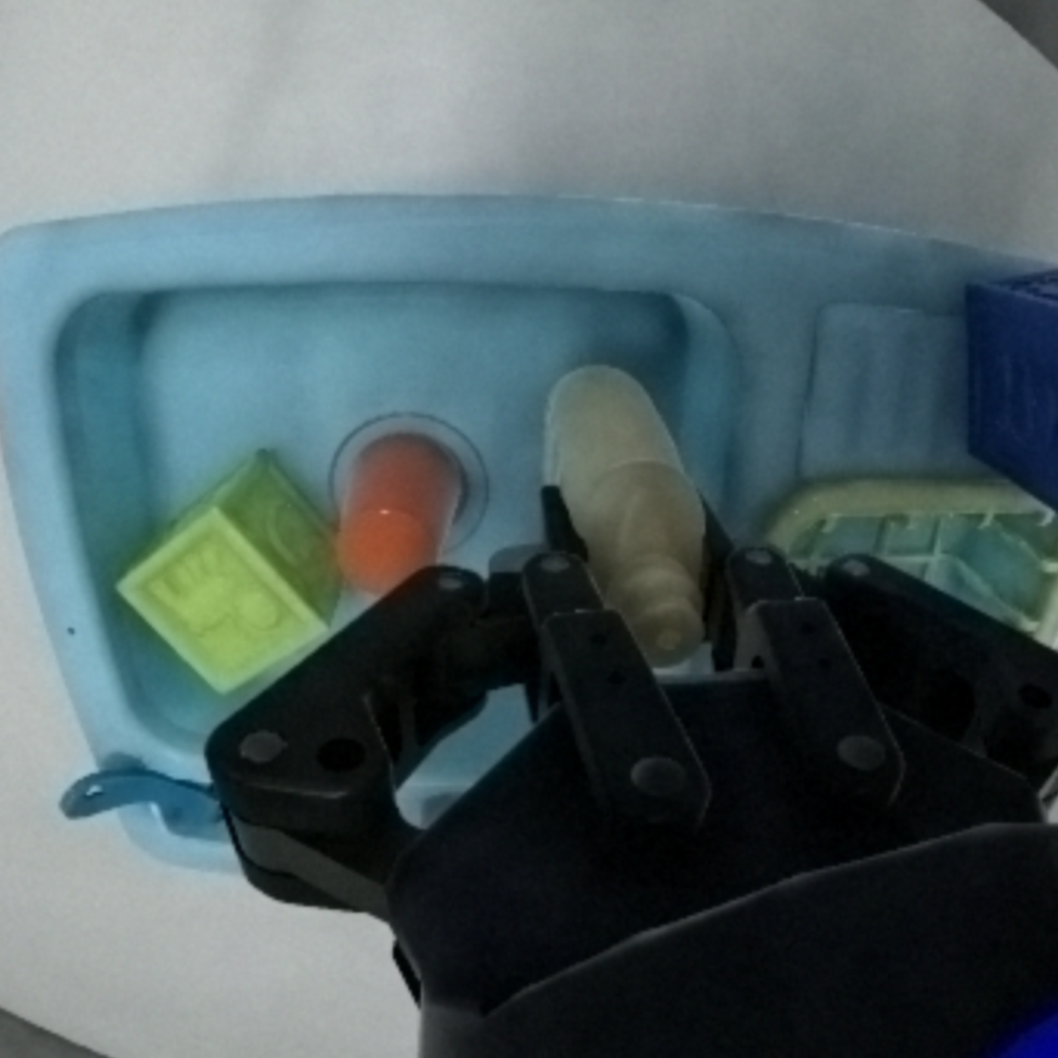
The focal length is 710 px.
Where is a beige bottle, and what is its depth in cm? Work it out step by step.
Location: (660, 505)
Opposite edges: (585, 538), (692, 484)
Size in pixels = √((692 - 585)² + (538 - 484)²) = 120 px
Real size ≈ 2.4 cm
Distance = focal length · real size / size in pixels = 710 · 2.4 / 120 = 14.2 cm
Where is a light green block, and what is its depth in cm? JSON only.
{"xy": [218, 595], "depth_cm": 21.4}
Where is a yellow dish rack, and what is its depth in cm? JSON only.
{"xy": [805, 508], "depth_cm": 18.6}
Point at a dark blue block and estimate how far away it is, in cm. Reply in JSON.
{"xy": [1040, 354], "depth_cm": 14.0}
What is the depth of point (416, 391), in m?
0.246
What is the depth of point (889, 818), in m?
0.065
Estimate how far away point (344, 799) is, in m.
0.074
